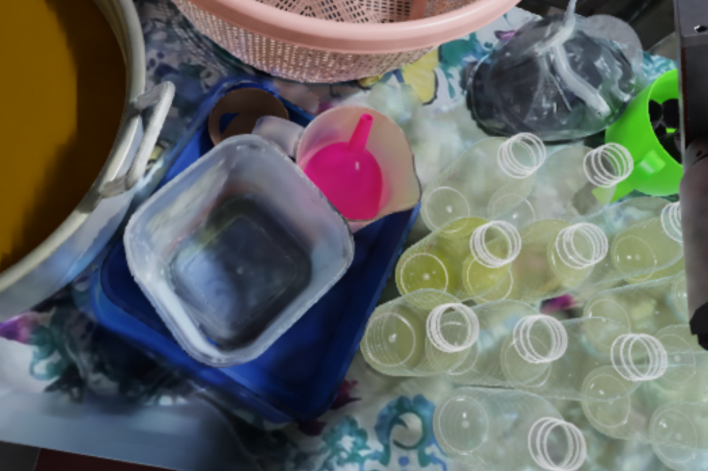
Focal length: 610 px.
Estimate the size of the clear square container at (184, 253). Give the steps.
Physical size ≈ 14.7 cm
Edge pixels: (159, 316), (309, 180)
Apparent size = √((309 − 159)² + (316 − 180)²) = 202 px
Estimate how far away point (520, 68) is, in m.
0.617
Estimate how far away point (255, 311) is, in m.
0.540
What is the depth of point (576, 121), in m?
0.624
